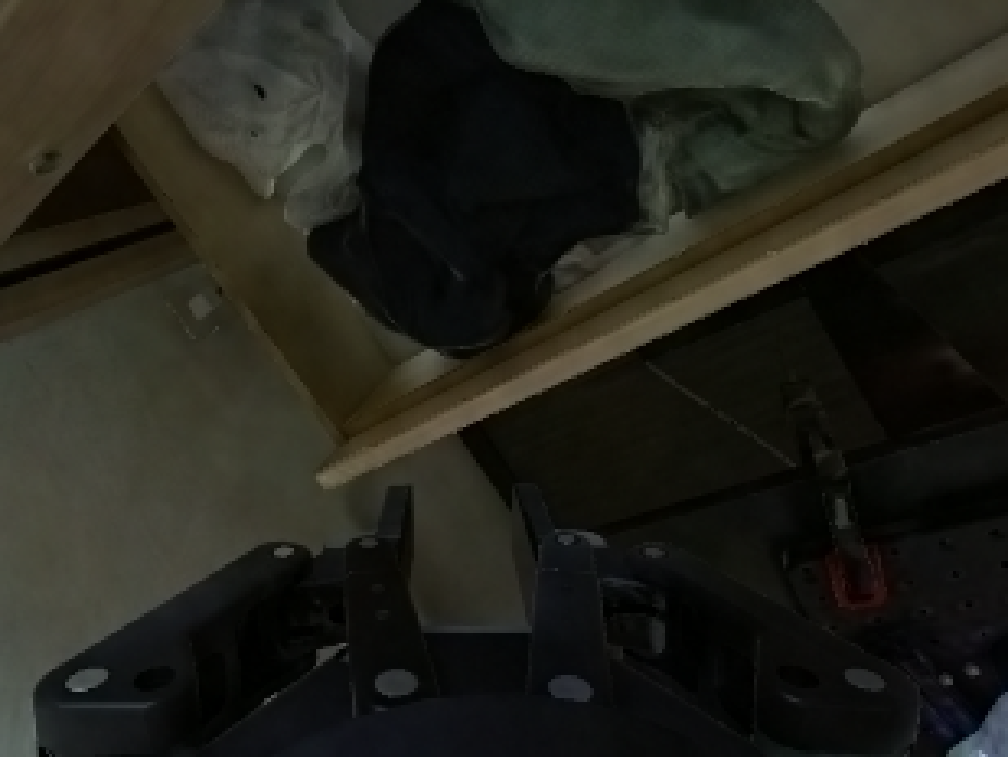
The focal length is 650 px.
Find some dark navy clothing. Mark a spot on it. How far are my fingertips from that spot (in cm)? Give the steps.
Where the fingertips would meet: pixel (463, 522), depth ≈ 19.5 cm
Dark navy clothing: pixel (445, 249), depth ≈ 45.4 cm
Ahead = object depth - fingertip depth = 45.4 - 19.5 = 25.9 cm
Right of the fingertips ≈ -0.6 cm
Down from the fingertips ≈ -12.9 cm
Distance = √(ahead² + right² + down²) = √(25.9² + (-0.6)² + (-12.9)²) = 28.9 cm
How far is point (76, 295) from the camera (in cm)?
62.2
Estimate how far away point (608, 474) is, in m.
1.280
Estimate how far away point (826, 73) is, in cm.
37.5
